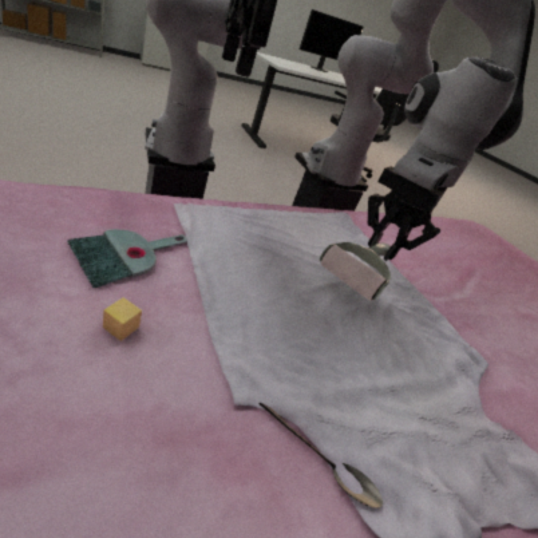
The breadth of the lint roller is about 10.1 cm.
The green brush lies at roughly 55.3 cm from the camera.
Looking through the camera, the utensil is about 35.7 cm away.
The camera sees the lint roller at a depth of 58.8 cm.
